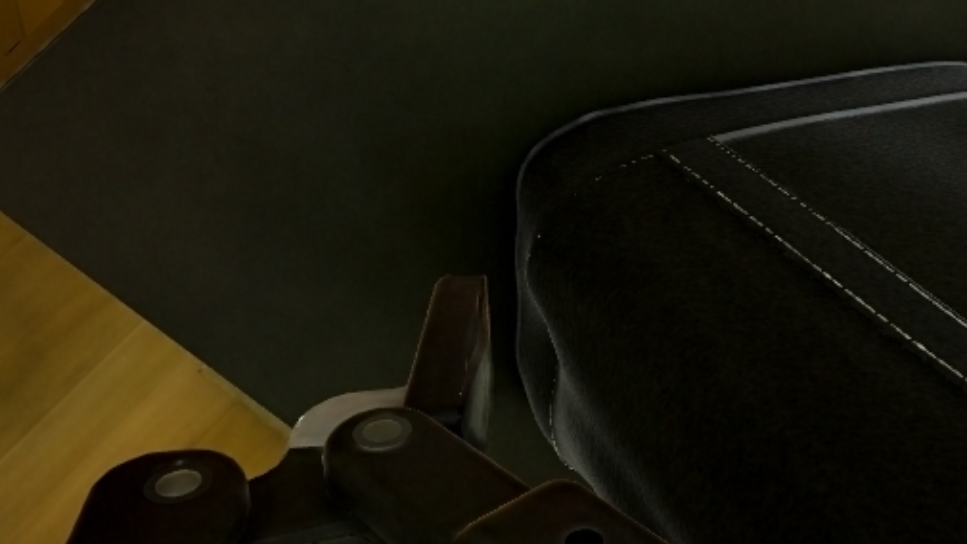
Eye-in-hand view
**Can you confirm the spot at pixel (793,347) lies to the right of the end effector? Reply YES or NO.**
YES

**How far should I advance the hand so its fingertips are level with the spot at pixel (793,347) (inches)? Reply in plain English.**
Depth-wise, along the approach, the spot at pixel (793,347) lies in front of the fingers by 6.8 inches.

